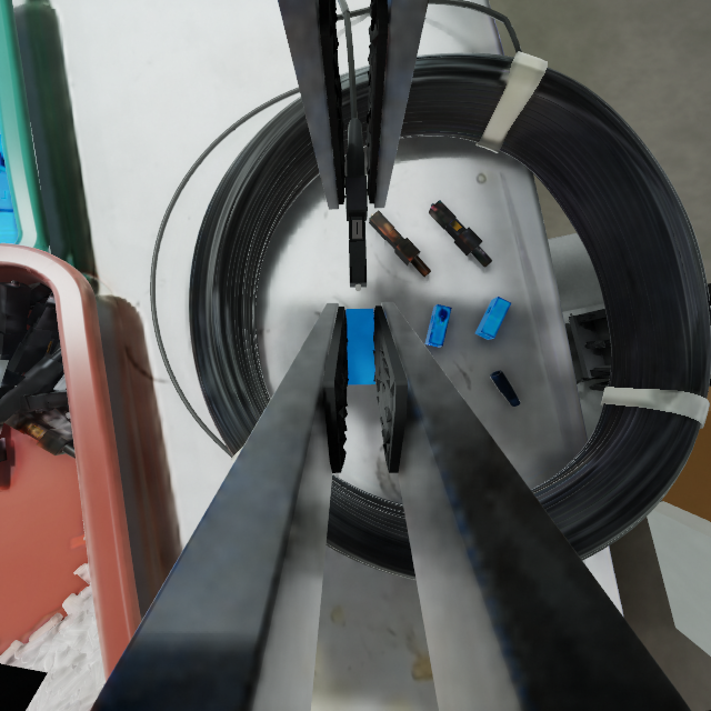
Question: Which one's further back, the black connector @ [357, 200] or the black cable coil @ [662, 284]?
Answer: The black cable coil.

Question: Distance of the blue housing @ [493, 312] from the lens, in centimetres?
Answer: 14.9 centimetres.

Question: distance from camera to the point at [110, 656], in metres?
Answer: 0.111 metres.

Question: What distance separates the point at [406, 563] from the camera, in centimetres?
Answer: 11.1 centimetres.

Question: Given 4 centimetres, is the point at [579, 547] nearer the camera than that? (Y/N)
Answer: N.

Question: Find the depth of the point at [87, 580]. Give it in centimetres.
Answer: 14.1 centimetres.

